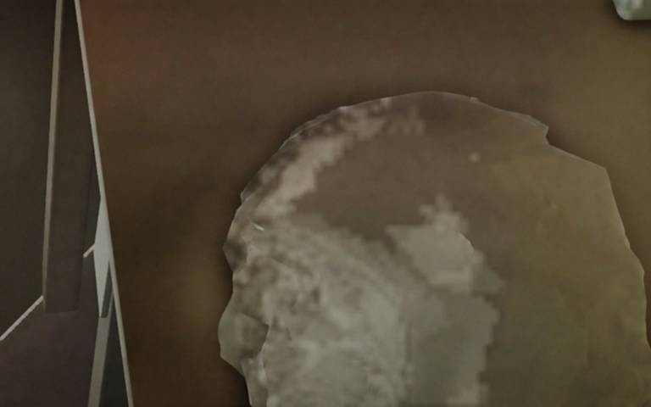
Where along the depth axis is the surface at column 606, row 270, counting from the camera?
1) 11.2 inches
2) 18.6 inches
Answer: 2) 18.6 inches
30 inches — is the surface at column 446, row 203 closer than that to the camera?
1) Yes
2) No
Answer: 1) Yes
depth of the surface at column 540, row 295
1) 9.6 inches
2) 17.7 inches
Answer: 2) 17.7 inches
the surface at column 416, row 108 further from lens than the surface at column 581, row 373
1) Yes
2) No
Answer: 1) Yes
